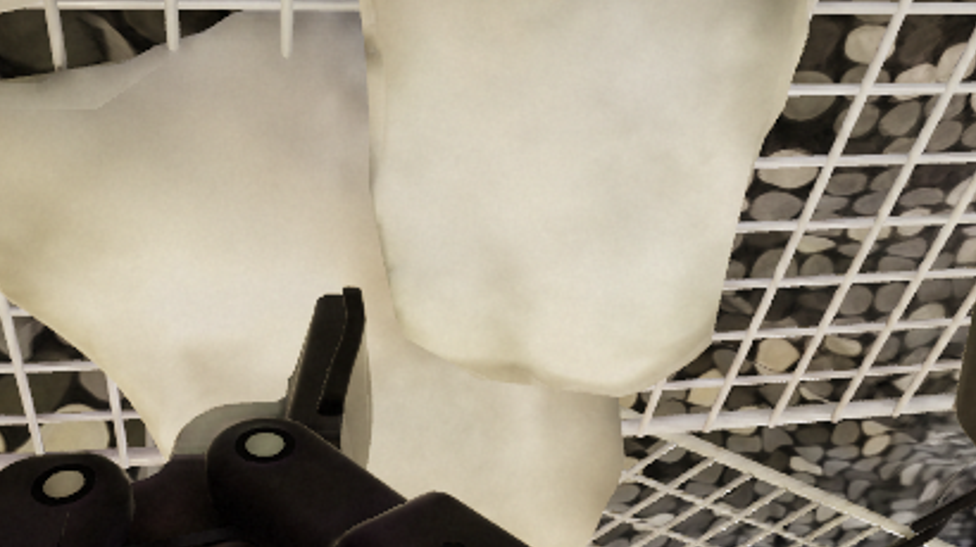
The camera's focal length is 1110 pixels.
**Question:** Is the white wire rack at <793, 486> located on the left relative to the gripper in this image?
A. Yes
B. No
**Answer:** B. No

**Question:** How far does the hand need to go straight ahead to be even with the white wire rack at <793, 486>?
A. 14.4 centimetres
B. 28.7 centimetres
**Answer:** B. 28.7 centimetres

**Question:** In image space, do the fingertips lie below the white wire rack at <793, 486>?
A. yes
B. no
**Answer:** B. no

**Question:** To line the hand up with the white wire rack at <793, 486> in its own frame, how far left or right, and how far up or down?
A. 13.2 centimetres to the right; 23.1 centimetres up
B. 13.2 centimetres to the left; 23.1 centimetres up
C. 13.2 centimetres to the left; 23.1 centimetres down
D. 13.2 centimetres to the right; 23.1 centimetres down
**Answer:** D. 13.2 centimetres to the right; 23.1 centimetres down

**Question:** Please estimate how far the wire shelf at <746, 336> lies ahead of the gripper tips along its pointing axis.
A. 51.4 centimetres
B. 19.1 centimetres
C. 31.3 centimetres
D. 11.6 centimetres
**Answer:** B. 19.1 centimetres

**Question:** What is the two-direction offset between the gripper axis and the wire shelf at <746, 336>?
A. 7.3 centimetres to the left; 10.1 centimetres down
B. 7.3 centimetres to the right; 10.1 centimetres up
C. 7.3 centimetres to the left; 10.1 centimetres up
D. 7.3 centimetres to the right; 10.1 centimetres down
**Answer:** D. 7.3 centimetres to the right; 10.1 centimetres down

